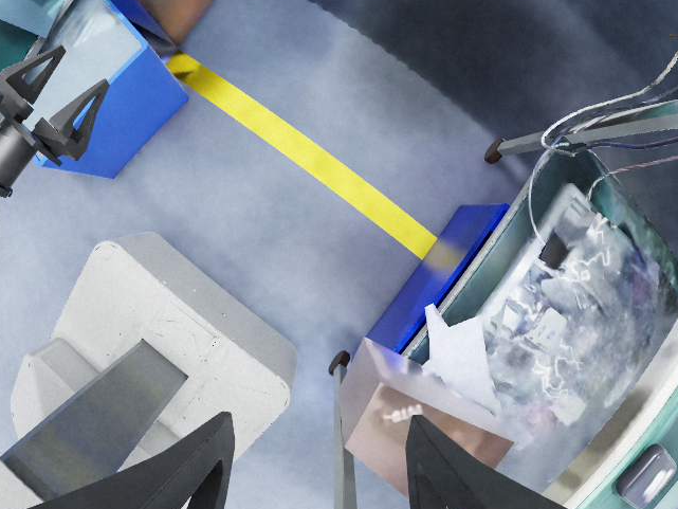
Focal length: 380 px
the black square block seen at (555, 248) vs the surface at (474, 1) farther:
the surface at (474, 1)
viewer distance to the surface at (336, 147):
34.1 inches
the white paper seen at (468, 347) distance to camera:
21.2 inches
the surface at (308, 218) depth value:
35.0 inches
